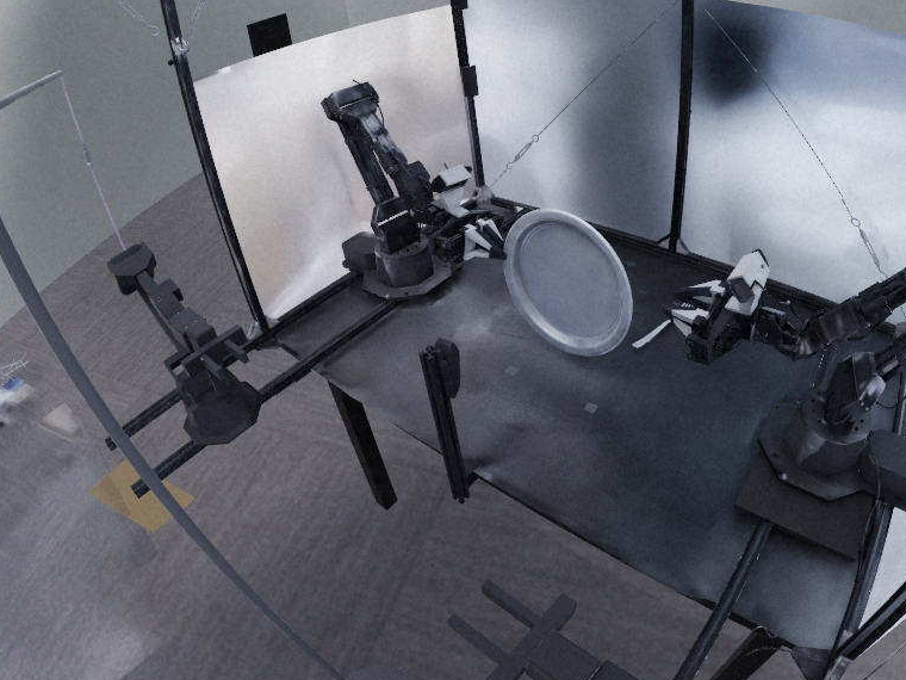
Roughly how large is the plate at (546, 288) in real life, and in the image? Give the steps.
Physical size ≈ 26.2 cm
Edges: (532, 211), (603, 354)
Size in pixels = √((603 − 532)² + (354 − 211)²) = 160 px
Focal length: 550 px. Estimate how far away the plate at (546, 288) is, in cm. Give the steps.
Depth = focal length × physical size ÷ size in pixels = 550 × 26.2 ÷ 160 = 90.1 cm
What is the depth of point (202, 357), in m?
0.684
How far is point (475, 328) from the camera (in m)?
1.116
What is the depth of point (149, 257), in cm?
86.2
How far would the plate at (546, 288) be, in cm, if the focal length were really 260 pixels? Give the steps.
Depth = focal length × physical size ÷ size in pixels = 260 × 26.2 ÷ 160 = 42.6 cm
